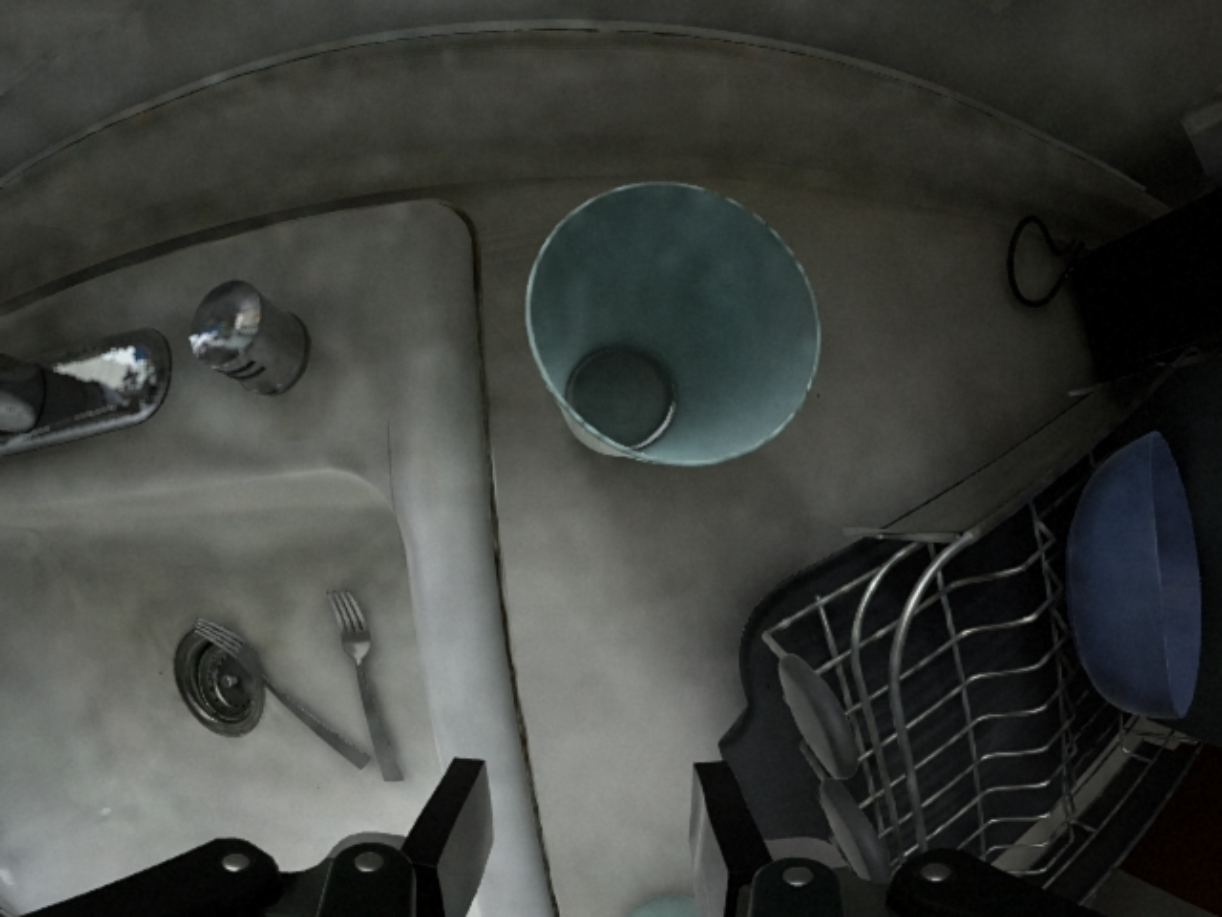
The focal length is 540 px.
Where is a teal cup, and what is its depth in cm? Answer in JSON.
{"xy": [684, 375], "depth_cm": 25.5}
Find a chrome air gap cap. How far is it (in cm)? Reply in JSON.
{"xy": [272, 358], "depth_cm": 21.4}
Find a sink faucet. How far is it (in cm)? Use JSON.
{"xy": [79, 396], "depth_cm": 20.8}
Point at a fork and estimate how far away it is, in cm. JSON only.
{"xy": [356, 757], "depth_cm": 39.8}
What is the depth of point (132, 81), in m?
0.148
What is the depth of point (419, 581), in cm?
23.9
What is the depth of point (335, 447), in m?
0.248
